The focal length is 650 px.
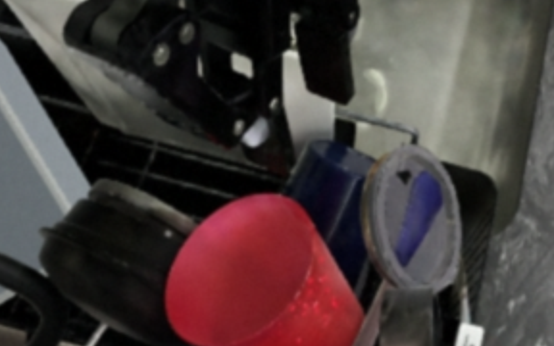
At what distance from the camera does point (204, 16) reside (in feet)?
0.722

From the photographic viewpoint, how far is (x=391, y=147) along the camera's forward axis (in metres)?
0.749

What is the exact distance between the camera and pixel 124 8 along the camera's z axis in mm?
179

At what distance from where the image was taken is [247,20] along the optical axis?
0.209 metres

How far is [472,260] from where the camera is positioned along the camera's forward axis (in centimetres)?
41.6

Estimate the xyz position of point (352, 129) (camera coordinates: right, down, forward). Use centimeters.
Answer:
(5.1, -2.9, 43.2)

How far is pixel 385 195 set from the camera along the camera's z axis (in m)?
0.355

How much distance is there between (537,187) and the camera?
562mm

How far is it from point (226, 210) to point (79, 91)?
0.189 m

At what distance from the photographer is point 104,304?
1.080ft

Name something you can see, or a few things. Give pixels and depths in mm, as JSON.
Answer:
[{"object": "black round disc", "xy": [87, 260], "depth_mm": 325}, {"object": "red cup", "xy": [243, 277], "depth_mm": 352}, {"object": "round lid", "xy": [424, 237], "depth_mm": 379}]

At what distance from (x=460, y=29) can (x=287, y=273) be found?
558mm

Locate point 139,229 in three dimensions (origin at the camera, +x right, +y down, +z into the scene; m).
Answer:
(-0.065, 0.028, 0.330)

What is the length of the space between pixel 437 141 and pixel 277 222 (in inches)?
18.03
